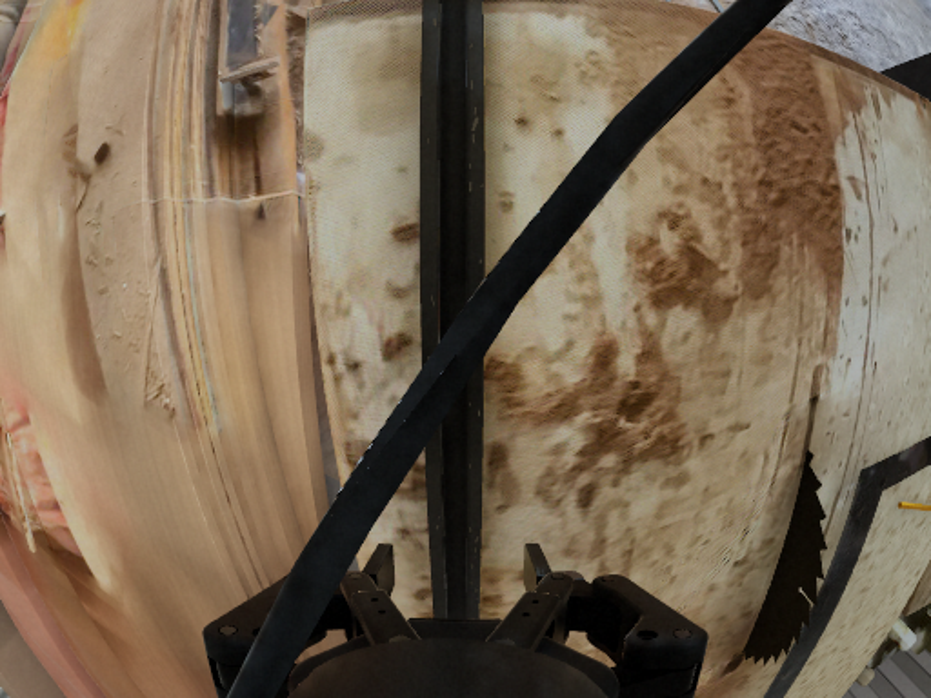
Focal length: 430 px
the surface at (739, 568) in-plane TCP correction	Right: 22.1 cm, down: 6.4 cm
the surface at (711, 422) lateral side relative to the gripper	Right
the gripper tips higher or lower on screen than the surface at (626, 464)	Lower
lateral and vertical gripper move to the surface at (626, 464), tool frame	Right: 10.0 cm, up: 3.8 cm
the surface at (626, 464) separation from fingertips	11.7 cm
